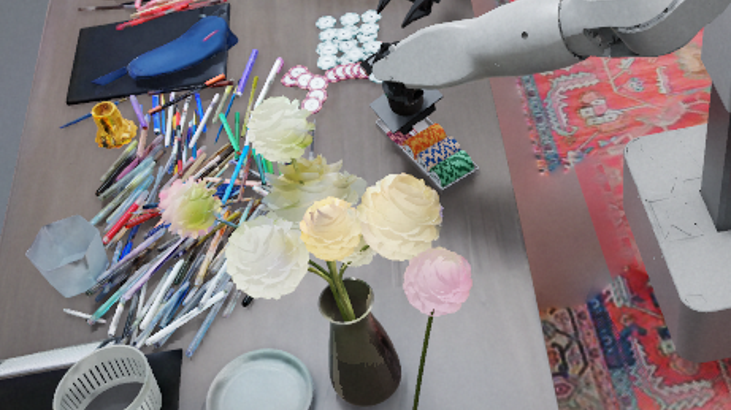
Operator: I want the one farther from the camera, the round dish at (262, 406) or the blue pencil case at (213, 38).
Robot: blue pencil case
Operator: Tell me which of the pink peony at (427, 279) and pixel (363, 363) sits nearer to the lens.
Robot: pink peony at (427, 279)
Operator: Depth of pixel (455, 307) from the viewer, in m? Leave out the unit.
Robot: 1.31
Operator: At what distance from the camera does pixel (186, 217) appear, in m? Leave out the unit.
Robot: 1.45
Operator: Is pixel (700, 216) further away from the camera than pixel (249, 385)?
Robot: yes
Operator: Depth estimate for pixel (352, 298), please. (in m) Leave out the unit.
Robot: 1.48
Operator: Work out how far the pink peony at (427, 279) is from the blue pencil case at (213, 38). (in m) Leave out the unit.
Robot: 1.00
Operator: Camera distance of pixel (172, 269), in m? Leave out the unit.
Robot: 1.77
